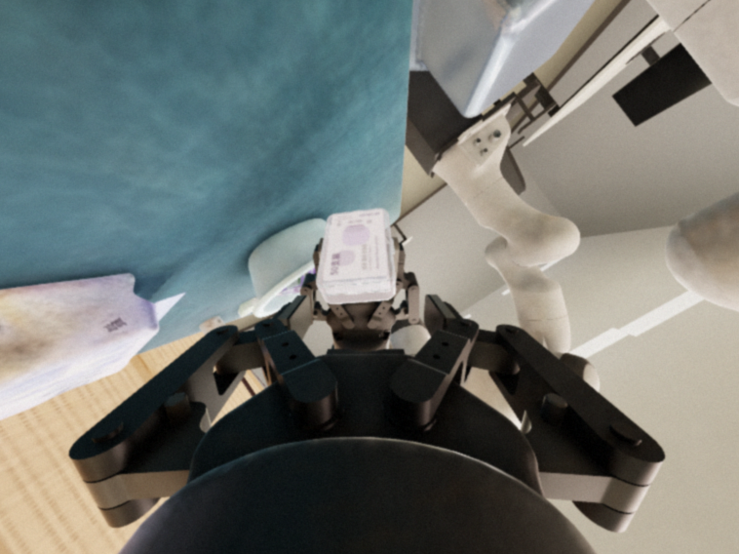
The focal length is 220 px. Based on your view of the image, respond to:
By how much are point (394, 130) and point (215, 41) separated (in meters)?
0.254

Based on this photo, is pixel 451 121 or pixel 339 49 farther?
pixel 451 121

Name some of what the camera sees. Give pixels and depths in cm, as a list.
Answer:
- light purple tissue pack [30, 363]: 15.8 cm

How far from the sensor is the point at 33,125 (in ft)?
0.356

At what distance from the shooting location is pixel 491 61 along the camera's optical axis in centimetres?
32.9

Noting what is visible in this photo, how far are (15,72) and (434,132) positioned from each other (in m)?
0.630

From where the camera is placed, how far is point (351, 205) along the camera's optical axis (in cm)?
48.9

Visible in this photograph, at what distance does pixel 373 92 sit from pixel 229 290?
449 millimetres

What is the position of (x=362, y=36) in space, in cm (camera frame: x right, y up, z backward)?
(-0.6, 19.3, -17.6)

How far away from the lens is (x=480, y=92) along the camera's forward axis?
385mm

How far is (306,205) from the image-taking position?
35.8 centimetres

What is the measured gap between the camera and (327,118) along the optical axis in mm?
226

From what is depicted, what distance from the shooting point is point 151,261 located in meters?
0.245

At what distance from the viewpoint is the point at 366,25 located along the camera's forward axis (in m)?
0.171

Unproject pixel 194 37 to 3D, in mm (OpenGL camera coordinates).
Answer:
(-95, 130, -118)

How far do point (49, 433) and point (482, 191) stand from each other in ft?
4.722

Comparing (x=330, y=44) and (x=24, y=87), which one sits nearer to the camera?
(x=24, y=87)

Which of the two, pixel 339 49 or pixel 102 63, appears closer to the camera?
pixel 102 63
